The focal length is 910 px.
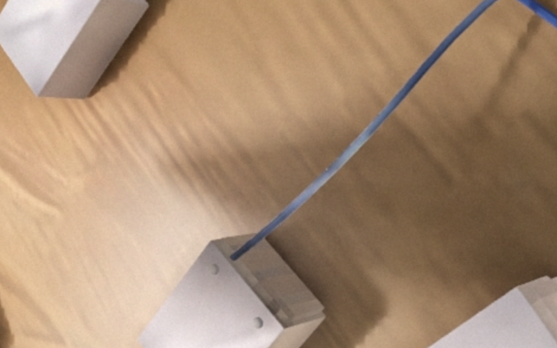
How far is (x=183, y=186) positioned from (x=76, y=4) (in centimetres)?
4.9

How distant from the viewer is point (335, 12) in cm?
18.9

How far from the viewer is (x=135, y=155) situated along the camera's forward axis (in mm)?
222

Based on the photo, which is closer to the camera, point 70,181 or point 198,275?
point 198,275

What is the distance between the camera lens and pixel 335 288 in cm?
19.1

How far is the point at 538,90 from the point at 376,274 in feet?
0.160

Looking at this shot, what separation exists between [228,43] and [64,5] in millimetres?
40

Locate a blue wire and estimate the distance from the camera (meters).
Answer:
(555, 20), 0.162 meters

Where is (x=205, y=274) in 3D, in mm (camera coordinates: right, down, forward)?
(-15, 21, 189)

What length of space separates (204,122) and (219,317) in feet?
0.156

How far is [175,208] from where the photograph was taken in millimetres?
215

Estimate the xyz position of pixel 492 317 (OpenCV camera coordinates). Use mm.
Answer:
(36, 24, 155)

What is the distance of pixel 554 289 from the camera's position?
0.158 meters

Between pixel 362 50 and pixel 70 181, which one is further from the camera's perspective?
pixel 70 181

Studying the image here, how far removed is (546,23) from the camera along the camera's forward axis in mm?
165

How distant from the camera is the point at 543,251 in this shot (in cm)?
16.7

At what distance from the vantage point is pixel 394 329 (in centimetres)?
18.4
